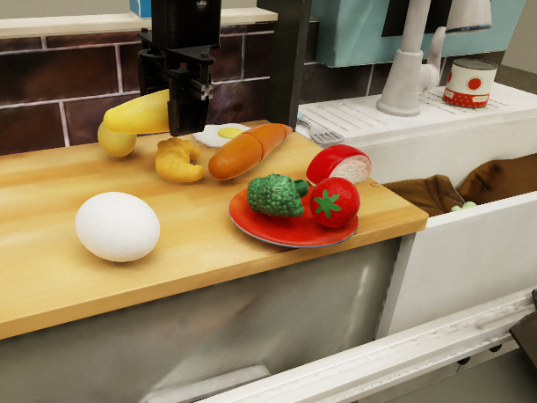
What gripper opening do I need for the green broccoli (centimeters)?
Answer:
Roughly 2.9 cm
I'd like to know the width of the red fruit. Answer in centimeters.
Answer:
Roughly 3.4 cm
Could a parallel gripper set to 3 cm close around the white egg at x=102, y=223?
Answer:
No
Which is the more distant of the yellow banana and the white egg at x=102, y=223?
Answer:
The yellow banana
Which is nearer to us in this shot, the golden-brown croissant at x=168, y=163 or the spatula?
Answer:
The golden-brown croissant
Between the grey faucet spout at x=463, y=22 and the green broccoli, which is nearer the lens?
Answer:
The green broccoli
